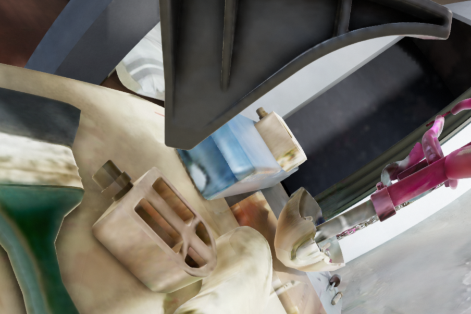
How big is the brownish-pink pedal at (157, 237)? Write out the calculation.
Actual size ≈ 9.3 cm
Edge pixels: (97, 170), (197, 281)
Size in the image = √((197 - 97)² + (281 - 170)²) = 149 px
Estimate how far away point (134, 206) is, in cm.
16.9
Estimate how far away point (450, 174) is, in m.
0.235
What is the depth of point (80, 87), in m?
0.248
